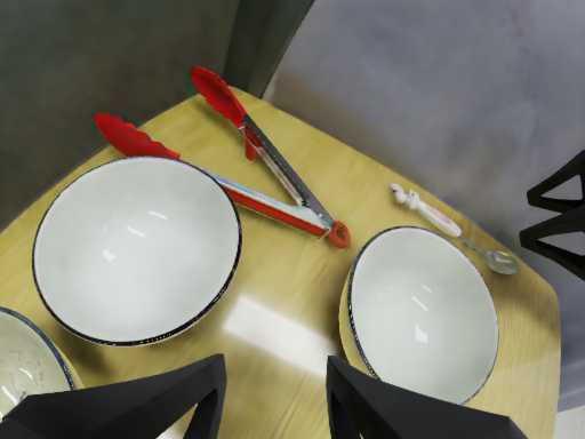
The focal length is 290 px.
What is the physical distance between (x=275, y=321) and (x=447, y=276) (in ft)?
0.459

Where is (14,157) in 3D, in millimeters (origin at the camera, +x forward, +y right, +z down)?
(155, -226, -51)

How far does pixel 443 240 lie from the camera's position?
200 mm

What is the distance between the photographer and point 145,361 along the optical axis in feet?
0.522

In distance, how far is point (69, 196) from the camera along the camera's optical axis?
15.2cm

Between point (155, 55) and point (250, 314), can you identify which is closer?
point (250, 314)

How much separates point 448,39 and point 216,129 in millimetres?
262

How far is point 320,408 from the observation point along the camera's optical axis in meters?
0.168

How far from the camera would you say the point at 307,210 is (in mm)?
240

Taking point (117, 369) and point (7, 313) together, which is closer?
point (7, 313)

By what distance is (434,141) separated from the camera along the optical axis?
0.953ft

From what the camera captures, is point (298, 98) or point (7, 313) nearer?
point (7, 313)

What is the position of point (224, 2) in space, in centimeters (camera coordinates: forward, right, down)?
(25.1, -7.4, -23.7)

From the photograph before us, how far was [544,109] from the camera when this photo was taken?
196 millimetres

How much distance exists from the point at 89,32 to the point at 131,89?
10.1 centimetres

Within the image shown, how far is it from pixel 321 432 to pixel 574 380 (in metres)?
0.751

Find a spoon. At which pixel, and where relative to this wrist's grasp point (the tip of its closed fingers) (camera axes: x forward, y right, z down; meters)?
[442, 223], offset (0.194, 0.173, -0.052)

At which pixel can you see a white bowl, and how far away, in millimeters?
(106, 233), 182 millimeters

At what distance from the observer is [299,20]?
0.917ft
